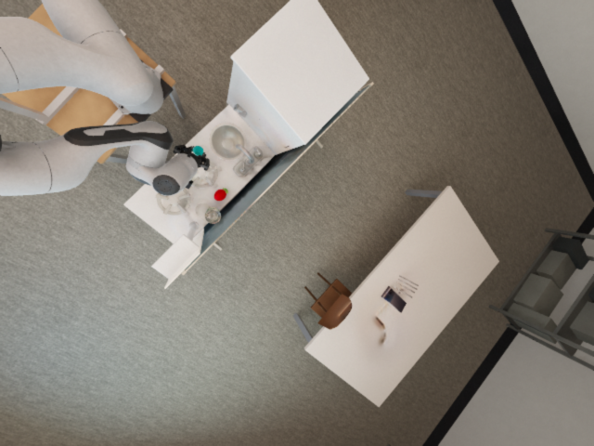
Question: What's the z-distance of point (303,295) from the camera?
(a) 6.4 feet (b) 13.1 feet
Answer: a

Question: please estimate depth for point (109,270)
(a) 0.8 feet (b) 2.7 feet (c) 1.4 feet (d) 5.0 feet
Answer: d

Question: Estimate the camera's range to point (178,389).
(a) 5.8 feet (b) 8.3 feet
Answer: a

Question: How far is point (213,395) from me, looking through this camera?
(a) 11.5 feet (b) 6.1 feet (c) 41.2 feet (d) 21.8 feet
Answer: b

Question: Now find how far point (109,270) is from point (109,159).
(a) 1.4 feet (b) 0.3 feet (c) 2.8 feet (d) 0.7 feet
Answer: c

Question: closest to cam between point (109,159) and point (428,145)?
(a) point (428,145) (b) point (109,159)
Answer: b

Question: What is the direct line distance between point (428,145) and point (303,295)?
(a) 3.0 feet (b) 1.7 feet (c) 5.1 feet (d) 8.7 feet
Answer: c

